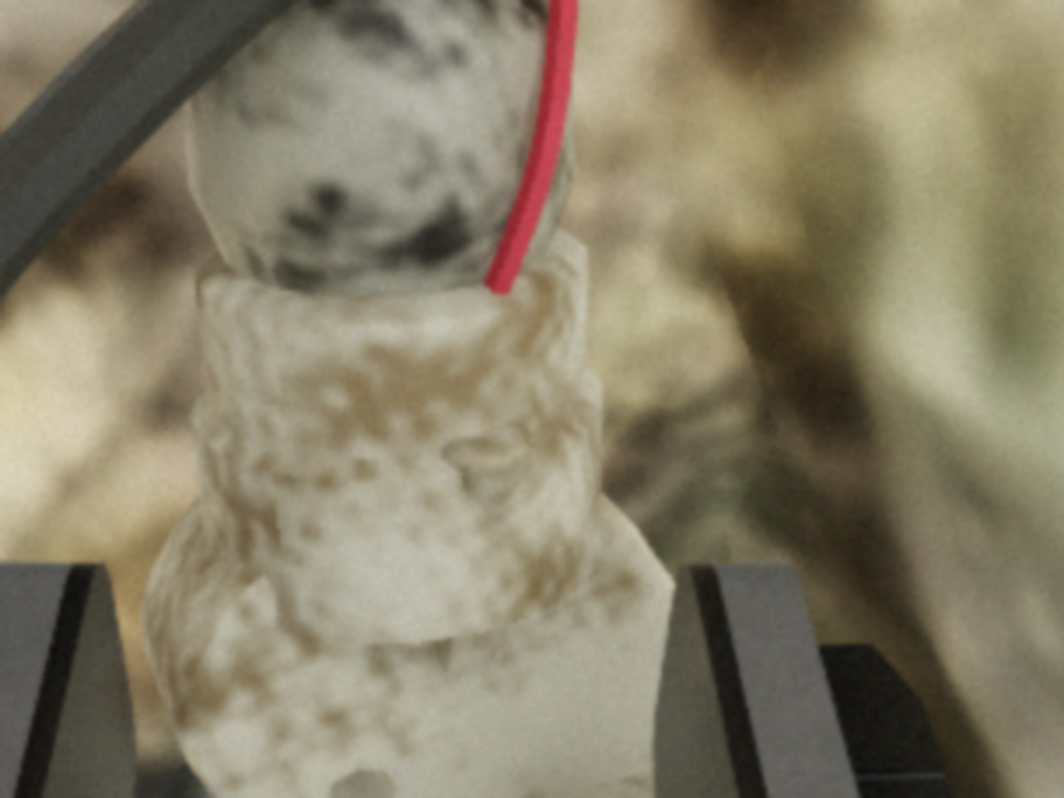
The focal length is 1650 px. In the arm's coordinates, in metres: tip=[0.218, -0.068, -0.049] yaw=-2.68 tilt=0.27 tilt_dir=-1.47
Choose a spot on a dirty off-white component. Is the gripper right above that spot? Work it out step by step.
Dirty off-white component: at (484, 698)
Where the gripper would land: (378, 627)
Error right in the picture ≈ 0.009 m
Error up in the picture ≈ -0.010 m
Picture right, in the arm's axes = (cos(yaw), sin(yaw)) = (cos(-2.68), sin(-2.68)) = (-0.895, -0.445)
Picture up, in the arm's axes = (-sin(yaw), cos(yaw)) = (0.445, -0.895)
Move = error right · picture right + error up · picture up = 0.009 · (-0.895, -0.445) + (-0.010) · (0.445, -0.895) = (-0.013, 0.005) m
New position = tip + move = (0.218, -0.068) + (-0.013, 0.005) = (0.205, -0.063) m
Distance to move = √((-0.013)² + 0.005²) = 0.014 m
Lined up (within 0.02 m)? 0.014 < 0.02, so yes
